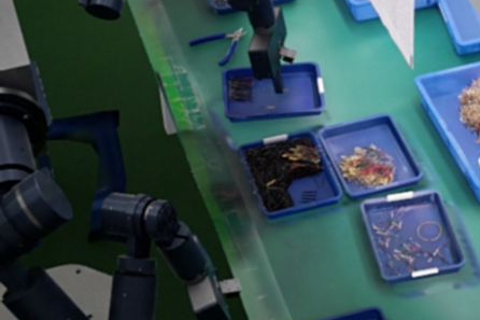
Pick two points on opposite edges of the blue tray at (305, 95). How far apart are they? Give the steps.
Real size ≈ 21.8 cm
Edge pixels: (222, 96), (322, 87)
Apparent size = √((322 − 222)² + (96 − 87)²) = 100 px
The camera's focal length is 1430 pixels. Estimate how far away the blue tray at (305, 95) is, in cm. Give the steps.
Depth = focal length × real size / apparent size = 1430 × 21.8 / 100 = 311.7 cm
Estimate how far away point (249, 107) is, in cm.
310.2
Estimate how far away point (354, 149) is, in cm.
298.6
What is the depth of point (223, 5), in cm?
338.9
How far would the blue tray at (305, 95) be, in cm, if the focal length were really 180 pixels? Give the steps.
Depth = focal length × real size / apparent size = 180 × 21.8 / 100 = 39.2 cm
